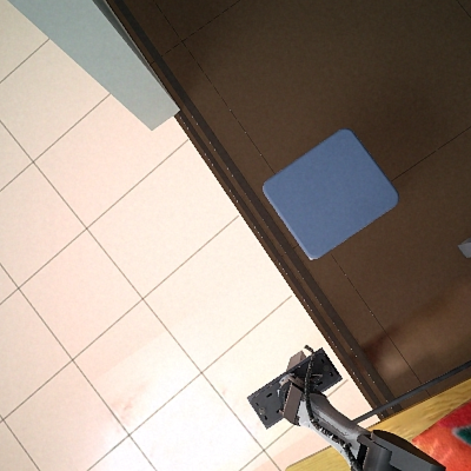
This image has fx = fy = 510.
Can I get the width of the stool at [326, 176] in m? 0.30 metres.
